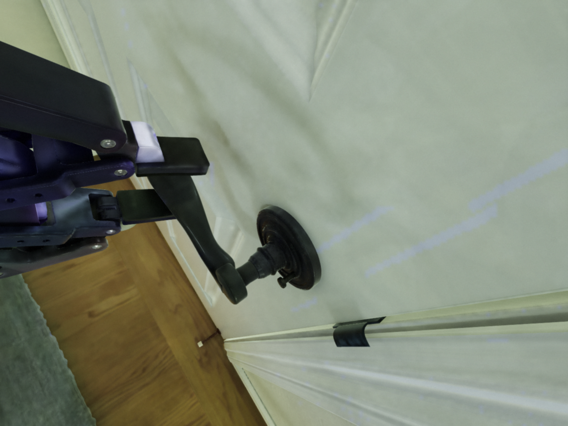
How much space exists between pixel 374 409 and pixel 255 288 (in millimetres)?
176

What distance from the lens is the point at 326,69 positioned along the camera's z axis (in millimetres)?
104

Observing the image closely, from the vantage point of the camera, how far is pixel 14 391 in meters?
0.771

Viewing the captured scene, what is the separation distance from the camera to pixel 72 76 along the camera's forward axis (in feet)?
0.331

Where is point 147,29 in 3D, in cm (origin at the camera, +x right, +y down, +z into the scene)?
(-11.2, -15.2, 22.8)

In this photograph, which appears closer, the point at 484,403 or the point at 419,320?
the point at 484,403

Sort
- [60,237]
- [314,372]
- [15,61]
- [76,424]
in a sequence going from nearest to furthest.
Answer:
1. [15,61]
2. [60,237]
3. [314,372]
4. [76,424]

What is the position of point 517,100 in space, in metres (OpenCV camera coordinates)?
(0.055, -0.026, 0.065)

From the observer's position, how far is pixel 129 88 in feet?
1.238

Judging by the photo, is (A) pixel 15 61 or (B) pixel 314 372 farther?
(B) pixel 314 372

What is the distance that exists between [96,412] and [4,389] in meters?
0.250

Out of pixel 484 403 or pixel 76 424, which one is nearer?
pixel 484 403

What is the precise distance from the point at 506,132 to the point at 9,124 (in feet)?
0.463

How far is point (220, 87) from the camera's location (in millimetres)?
174

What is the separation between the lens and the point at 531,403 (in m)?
0.087

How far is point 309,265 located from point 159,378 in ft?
3.144

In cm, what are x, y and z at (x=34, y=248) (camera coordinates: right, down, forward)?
(-14.9, 2.1, 16.4)

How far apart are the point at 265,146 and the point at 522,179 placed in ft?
0.397

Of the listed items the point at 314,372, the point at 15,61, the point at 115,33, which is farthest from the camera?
the point at 115,33

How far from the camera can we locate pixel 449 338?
11.2 centimetres

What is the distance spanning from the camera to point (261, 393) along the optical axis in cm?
74.1

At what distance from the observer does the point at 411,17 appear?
0.074m

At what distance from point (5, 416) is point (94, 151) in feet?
2.862
